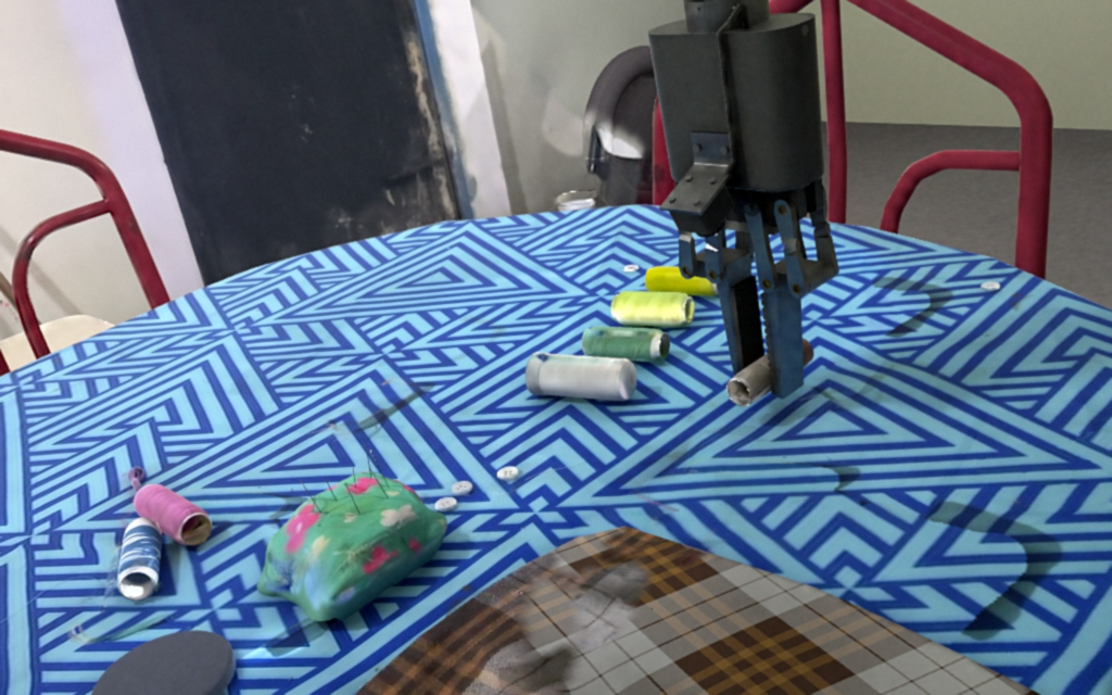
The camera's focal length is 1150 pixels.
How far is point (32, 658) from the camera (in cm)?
56.7
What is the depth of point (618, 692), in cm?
46.2
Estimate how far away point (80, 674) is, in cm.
54.7
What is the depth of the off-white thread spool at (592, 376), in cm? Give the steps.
Real span: about 7.0 cm
Edges: (525, 372), (636, 380)
Span in pixels = sqrt((636 - 525)^2 + (380 - 372)^2) = 111 px
Distance = focal length * real span / span in pixels = 1150 * 7.0 / 111 = 72.5 cm
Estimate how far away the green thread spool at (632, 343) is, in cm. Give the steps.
Real span: about 5.9 cm
Edges: (582, 341), (669, 346)
Span in pixels = sqrt((669 - 582)^2 + (346 - 341)^2) = 87 px
Distance = focal length * real span / span in pixels = 1150 * 5.9 / 87 = 78.0 cm
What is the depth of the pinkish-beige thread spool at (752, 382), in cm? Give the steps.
Real span: about 2.6 cm
Edges: (730, 398), (768, 372)
Span in pixels = sqrt((768 - 730)^2 + (398 - 372)^2) = 46 px
Distance = focal length * real span / span in pixels = 1150 * 2.6 / 46 = 65.0 cm
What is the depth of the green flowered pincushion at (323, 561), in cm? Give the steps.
Real span: about 8.7 cm
Edges: (273, 597), (417, 495)
Span in pixels = sqrt((417 - 273)^2 + (597 - 495)^2) = 176 px
Distance = focal length * real span / span in pixels = 1150 * 8.7 / 176 = 56.8 cm
